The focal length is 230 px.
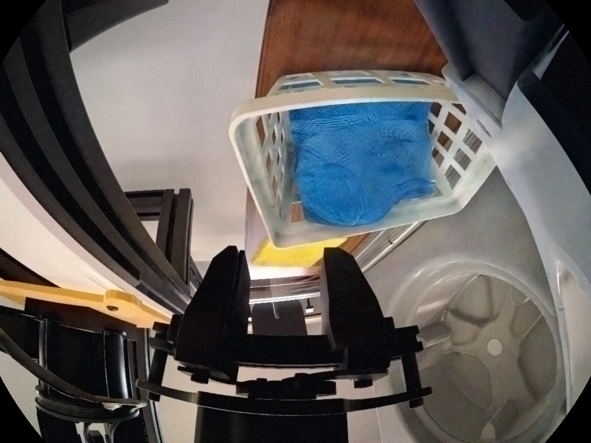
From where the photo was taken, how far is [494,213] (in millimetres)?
138

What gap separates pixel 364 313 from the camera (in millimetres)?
66

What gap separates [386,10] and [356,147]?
0.297 ft

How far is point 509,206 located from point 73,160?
0.266m

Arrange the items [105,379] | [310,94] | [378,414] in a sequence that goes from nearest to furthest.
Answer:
[310,94] → [105,379] → [378,414]

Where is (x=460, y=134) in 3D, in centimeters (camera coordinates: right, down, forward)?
(10.8, -5.7, 11.6)

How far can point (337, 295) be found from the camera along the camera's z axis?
74mm

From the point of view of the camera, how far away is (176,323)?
0.221 ft

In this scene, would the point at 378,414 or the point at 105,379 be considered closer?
the point at 105,379

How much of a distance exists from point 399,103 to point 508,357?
0.326 meters

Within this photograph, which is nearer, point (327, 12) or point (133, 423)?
point (327, 12)

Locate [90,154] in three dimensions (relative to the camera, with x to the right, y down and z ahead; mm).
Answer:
(-84, -28, 65)

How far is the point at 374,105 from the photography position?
0.126m

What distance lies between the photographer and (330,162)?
14.5cm

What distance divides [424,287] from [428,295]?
20 millimetres

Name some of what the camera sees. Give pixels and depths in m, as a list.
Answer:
- white basket (275, 104): 0.062 m

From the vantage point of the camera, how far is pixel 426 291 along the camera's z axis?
0.251 meters

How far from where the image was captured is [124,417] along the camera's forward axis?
9.0 cm
